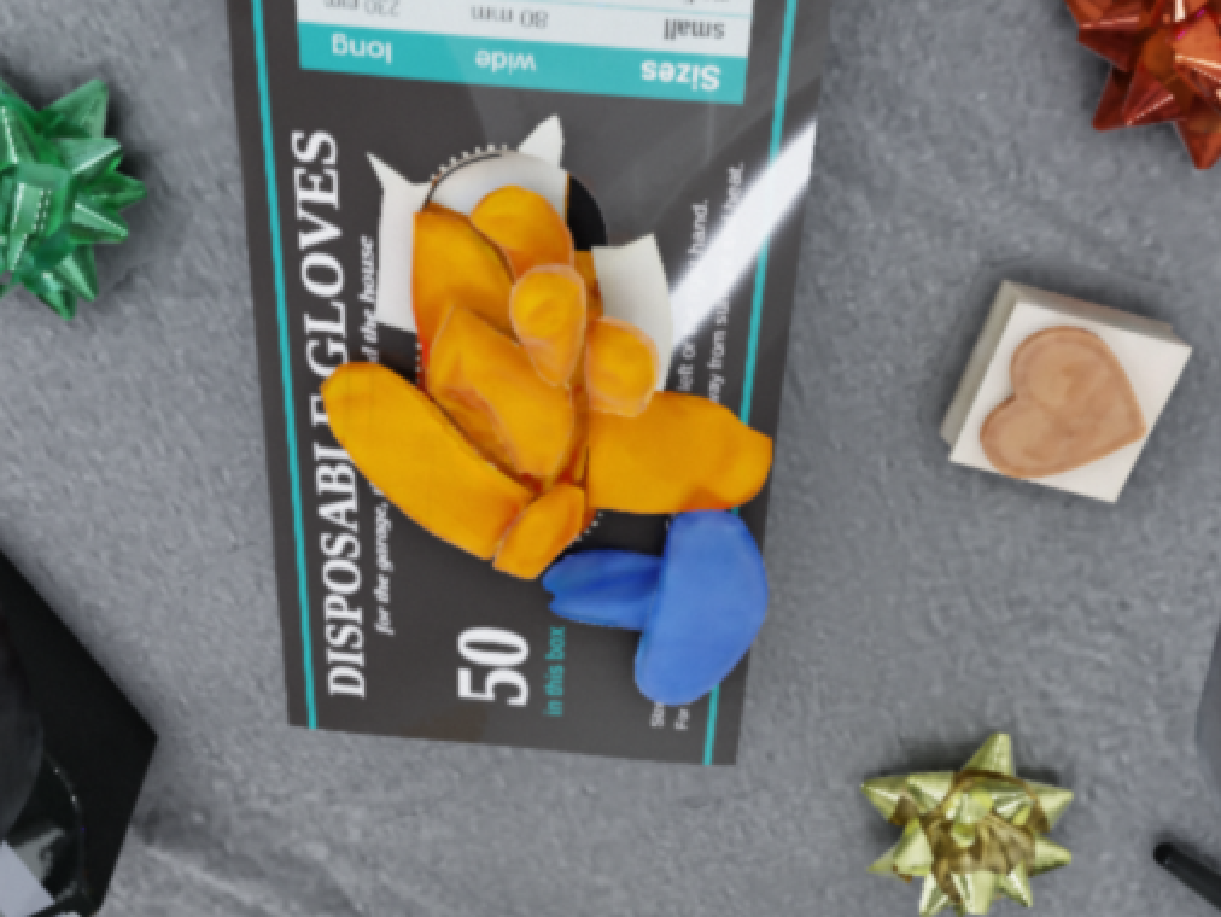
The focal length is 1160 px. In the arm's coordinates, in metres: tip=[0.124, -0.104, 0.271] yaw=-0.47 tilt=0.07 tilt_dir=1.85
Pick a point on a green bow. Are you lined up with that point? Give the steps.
Green bow: at (13, 218)
Where the gripper would land: (679, 92)
Gap right in the picture ≈ -0.177 m
Gap up in the picture ≈ -0.040 m
Picture right, in the arm's axes = (cos(yaw), sin(yaw)) = (cos(-0.47), sin(-0.47)) = (0.892, -0.453)
Picture up, in the arm's axes = (-sin(yaw), cos(yaw)) = (0.453, 0.892)
Move = gap right × picture right + gap up × picture up = -0.177 × (0.892, -0.453) + (-0.040) × (0.453, 0.892) = (-0.176, 0.045) m
New position = tip + move = (0.124, -0.104) + (-0.176, 0.045) = (-0.052, -0.059) m
Distance to move = √((-0.176)² + 0.045²) = 0.182 m
Lined up (within 0.02 m)? 0.182 ≥ 0.02, so no
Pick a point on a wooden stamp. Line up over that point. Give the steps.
Wooden stamp: at (1055, 418)
Where the gripper would land: (679, 92)
Gap right in the picture ≈ 0.103 m
Gap up in the picture ≈ -0.095 m
Picture right, in the arm's axes = (cos(yaw), sin(yaw)) = (cos(-0.47), sin(-0.47)) = (0.892, -0.453)
Picture up, in the arm's axes = (-sin(yaw), cos(yaw)) = (0.453, 0.892)
Move = gap right × picture right + gap up × picture up = 0.103 × (0.892, -0.453) + (-0.095) × (0.453, 0.892) = (0.049, -0.131) m
New position = tip + move = (0.124, -0.104) + (0.049, -0.131) = (0.173, -0.235) m
Distance to move = √(0.049² + (-0.131)²) = 0.140 m
Lined up already (within 0.02 m)? 0.140 ≥ 0.02, so no
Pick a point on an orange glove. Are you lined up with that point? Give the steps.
Orange glove: at (582, 396)
Where the gripper would land: (679, 92)
Gap right in the picture ≈ -0.022 m
Gap up in the picture ≈ -0.069 m
Picture right, in the arm's axes = (cos(yaw), sin(yaw)) = (cos(-0.47), sin(-0.47)) = (0.892, -0.453)
Picture up, in the arm's axes = (-sin(yaw), cos(yaw)) = (0.453, 0.892)
Move = gap right × picture right + gap up × picture up = -0.022 × (0.892, -0.453) + (-0.069) × (0.453, 0.892) = (-0.051, -0.052) m
New position = tip + move = (0.124, -0.104) + (-0.051, -0.052) = (0.073, -0.156) m
Distance to move = √((-0.051)² + (-0.052)²) = 0.073 m
Lined up (within 0.02 m)? 0.073 ≥ 0.02, so no
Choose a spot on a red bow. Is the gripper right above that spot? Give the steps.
Red bow: at (1171, 37)
Where the gripper would land: (679, 92)
Gap right in the picture ≈ 0.114 m
Gap up in the picture ≈ 0.007 m
Picture right, in the arm's axes = (cos(yaw), sin(yaw)) = (cos(-0.47), sin(-0.47)) = (0.892, -0.453)
Picture up, in the arm's axes = (-sin(yaw), cos(yaw)) = (0.453, 0.892)
Move = gap right × picture right + gap up × picture up = 0.114 × (0.892, -0.453) + 0.007 × (0.453, 0.892) = (0.105, -0.045) m
New position = tip + move = (0.124, -0.104) + (0.105, -0.045) = (0.229, -0.149) m
Distance to move = √(0.105² + (-0.045)²) = 0.114 m
Lined up (within 0.02 m)? 0.114 ≥ 0.02, so no
